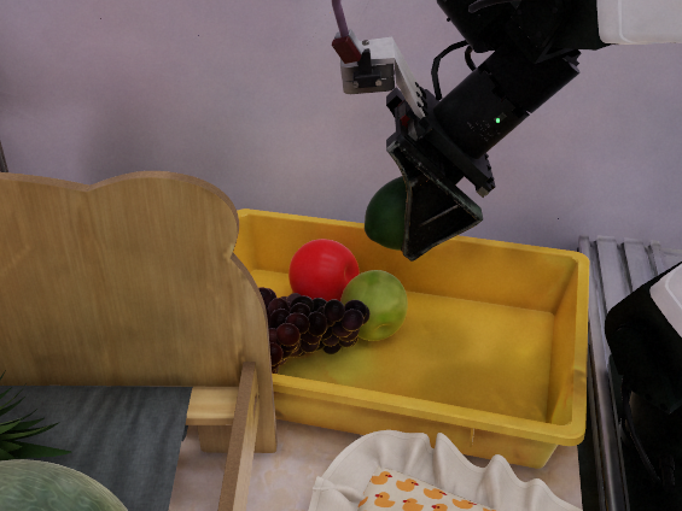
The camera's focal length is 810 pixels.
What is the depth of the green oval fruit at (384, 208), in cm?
70.7
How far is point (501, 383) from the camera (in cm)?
73.9
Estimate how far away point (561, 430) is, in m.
0.608
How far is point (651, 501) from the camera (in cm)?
60.7
